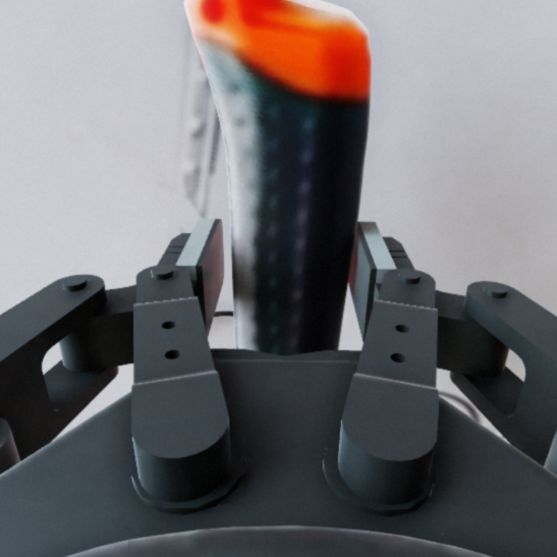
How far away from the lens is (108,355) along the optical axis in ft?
0.373

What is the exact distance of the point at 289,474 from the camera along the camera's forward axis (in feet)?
0.217

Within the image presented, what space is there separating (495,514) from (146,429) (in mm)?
44

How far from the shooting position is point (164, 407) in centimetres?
6.5

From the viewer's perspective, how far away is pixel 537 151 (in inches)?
6.74

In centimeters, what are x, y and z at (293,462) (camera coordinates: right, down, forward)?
(0.2, 2.5, 6.8)

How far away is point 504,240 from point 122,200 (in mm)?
157

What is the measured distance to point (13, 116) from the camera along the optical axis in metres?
0.190

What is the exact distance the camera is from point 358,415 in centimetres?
6.4

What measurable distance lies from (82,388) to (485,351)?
89 millimetres

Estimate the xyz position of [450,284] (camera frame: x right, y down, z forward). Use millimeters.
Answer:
(74, 3, 211)

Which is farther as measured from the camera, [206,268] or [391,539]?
[206,268]

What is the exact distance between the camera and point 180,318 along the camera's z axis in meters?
0.089

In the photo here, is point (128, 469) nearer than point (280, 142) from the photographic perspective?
Yes

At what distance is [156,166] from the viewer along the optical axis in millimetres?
195

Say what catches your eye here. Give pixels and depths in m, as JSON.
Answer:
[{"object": "orange black utility knife", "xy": [270, 101], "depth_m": 0.122}]

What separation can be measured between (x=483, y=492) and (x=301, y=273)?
88 millimetres

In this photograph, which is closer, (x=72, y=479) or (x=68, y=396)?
(x=72, y=479)
